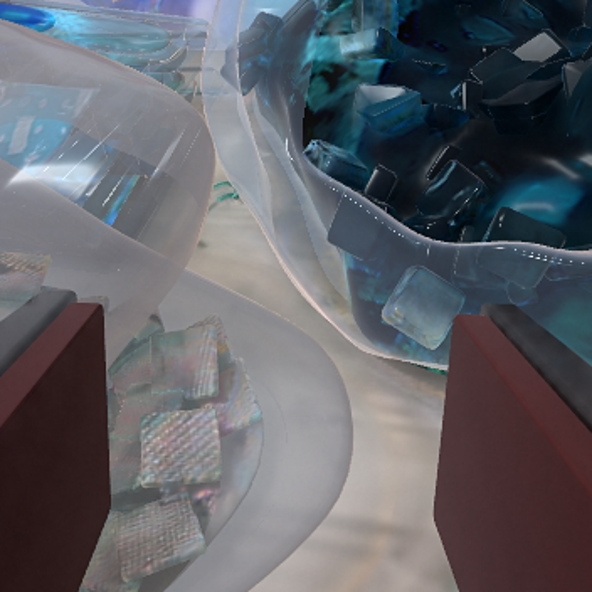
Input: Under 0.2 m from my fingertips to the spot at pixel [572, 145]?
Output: yes
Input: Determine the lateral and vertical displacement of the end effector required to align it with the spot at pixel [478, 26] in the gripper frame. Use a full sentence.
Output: To line the gripper up with the spot at pixel [478, 26] in its own frame, it should move 7 cm right and 5 cm up.
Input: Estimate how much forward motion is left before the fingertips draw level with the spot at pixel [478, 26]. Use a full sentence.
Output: Along the gripper's pointing direction, the spot at pixel [478, 26] lies ahead of the fingertips by 20 cm.
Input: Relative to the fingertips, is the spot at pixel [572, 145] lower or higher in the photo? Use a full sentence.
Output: The spot at pixel [572, 145] is higher in the photo.
